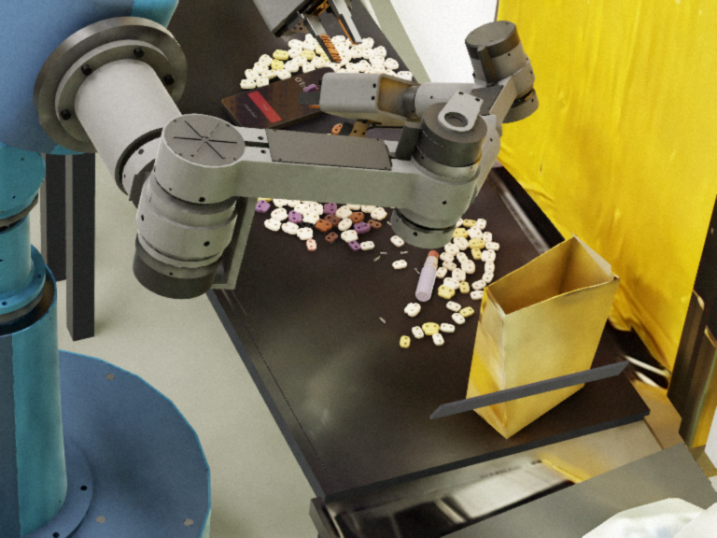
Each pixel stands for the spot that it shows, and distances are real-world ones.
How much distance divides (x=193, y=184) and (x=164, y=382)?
4.604 feet

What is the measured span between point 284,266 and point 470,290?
0.220 metres

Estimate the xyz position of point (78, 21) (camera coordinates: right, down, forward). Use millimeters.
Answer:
(-288, -254, 2424)

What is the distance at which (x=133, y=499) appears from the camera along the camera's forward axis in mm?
3112

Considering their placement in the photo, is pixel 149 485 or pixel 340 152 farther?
pixel 149 485

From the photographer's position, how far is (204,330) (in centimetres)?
371.6

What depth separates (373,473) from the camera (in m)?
2.547

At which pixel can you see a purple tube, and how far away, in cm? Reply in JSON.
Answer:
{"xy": [428, 267], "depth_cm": 276.1}

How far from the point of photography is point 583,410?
8.658 ft

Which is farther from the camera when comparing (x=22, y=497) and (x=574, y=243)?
(x=22, y=497)

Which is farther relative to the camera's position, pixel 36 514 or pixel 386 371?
pixel 36 514

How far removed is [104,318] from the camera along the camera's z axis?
3.718 m

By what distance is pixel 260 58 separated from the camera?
303.2 cm

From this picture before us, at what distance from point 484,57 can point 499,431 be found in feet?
1.354

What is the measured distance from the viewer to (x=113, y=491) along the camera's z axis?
122.79 inches

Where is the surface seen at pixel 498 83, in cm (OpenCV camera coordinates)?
(15.4, -20.4, 259.0)

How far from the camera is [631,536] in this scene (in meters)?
2.478

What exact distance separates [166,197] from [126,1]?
0.256 metres
